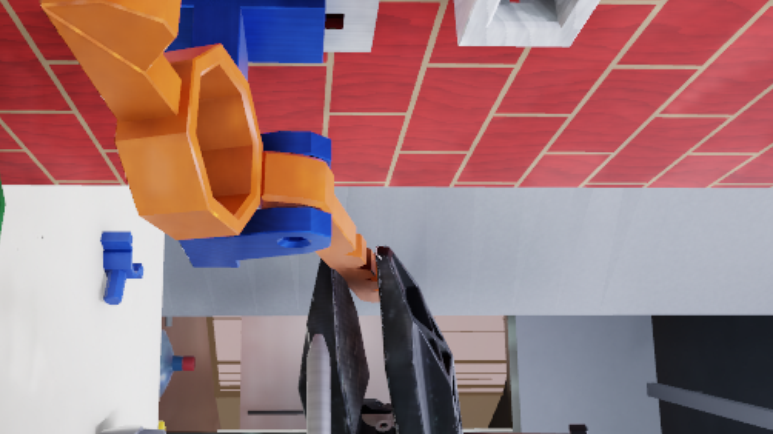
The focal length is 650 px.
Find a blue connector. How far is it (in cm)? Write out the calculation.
Location: (117, 259)
Edge pixels: (121, 230), (124, 290)
Size in pixels = sqrt((124 - 121)**2 + (290 - 230)**2) = 60 px
Actual size ~ 4.3 cm
Depth = focal length * actual size / size in pixels = 650 * 4.3 / 60 = 46.6 cm
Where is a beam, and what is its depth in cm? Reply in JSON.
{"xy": [214, 143], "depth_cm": 12.0}
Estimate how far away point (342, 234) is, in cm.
14.2
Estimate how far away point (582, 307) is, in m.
1.247
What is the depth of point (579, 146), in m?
0.210
